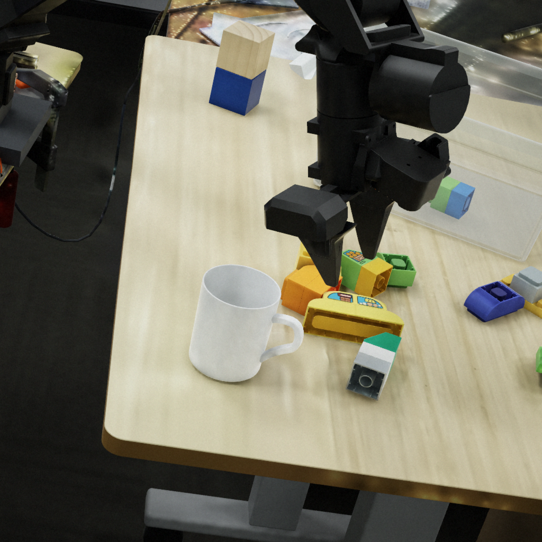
### Tell me: the blue block at (x=234, y=100) or the long yellow block at (x=333, y=311), which is nearer the camera?
The long yellow block is closest.

### What's the camera depth reading for the white mug at (x=246, y=314)?
That's 1.10 meters.

### I need to know which is nearer the camera, the blue toy brick at (x=507, y=303) or the surface at (x=256, y=98).
The closer one is the blue toy brick at (x=507, y=303).

